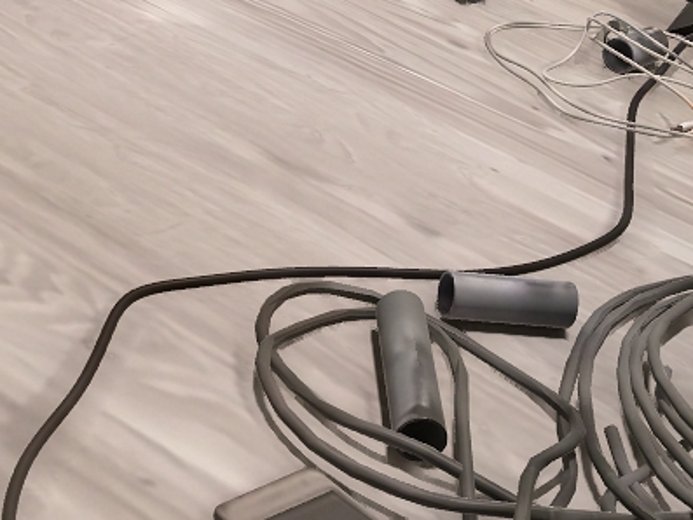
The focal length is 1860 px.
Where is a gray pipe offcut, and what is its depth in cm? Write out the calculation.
Position in the image: (411, 381)
Edges: (384, 376), (434, 368)
Size in the image = √((434 − 384)² + (376 − 368)²) = 51 px
Physical size ≈ 2.9 cm
Depth = focal length × physical size ÷ size in the image = 1860 × 2.9 ÷ 51 = 105.8 cm
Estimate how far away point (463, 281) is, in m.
1.153
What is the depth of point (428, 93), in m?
1.461
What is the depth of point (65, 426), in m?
0.987
